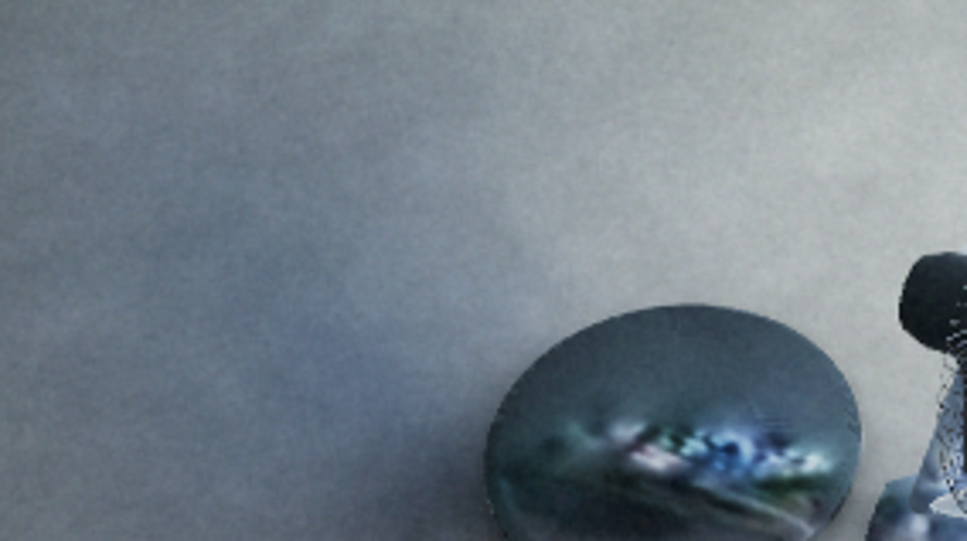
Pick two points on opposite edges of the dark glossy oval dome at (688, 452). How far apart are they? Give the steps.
Actual span ~ 46.6 cm
Edges: (483, 452), (861, 452)
Span in the image = 861 - 483 = 378 px
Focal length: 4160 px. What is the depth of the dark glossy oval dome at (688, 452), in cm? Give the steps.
Depth = focal length * actual span / span in the image = 4160 * 46.6 / 378 = 512.8 cm
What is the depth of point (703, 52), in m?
5.497
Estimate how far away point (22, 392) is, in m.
5.248
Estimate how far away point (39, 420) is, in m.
5.220
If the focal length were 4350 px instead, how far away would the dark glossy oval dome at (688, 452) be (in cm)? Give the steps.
Depth = focal length * actual span / span in the image = 4350 * 46.6 / 378 = 536.3 cm
